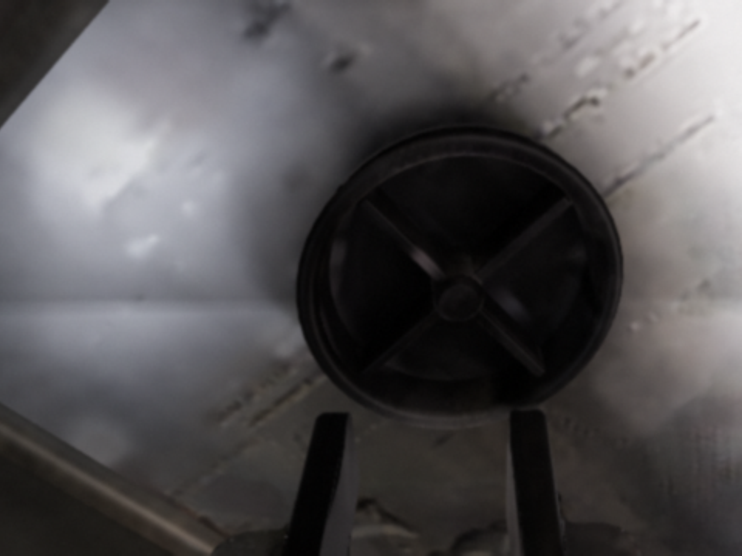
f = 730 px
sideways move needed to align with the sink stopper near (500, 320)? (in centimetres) 1.6cm right
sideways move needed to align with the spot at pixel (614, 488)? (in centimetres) 6.0cm right
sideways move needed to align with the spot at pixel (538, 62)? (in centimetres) 2.5cm right
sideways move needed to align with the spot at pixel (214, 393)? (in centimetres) 7.5cm left
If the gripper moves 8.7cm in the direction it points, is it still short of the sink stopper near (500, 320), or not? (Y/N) N
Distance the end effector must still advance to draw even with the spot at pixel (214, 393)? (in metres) 0.069m
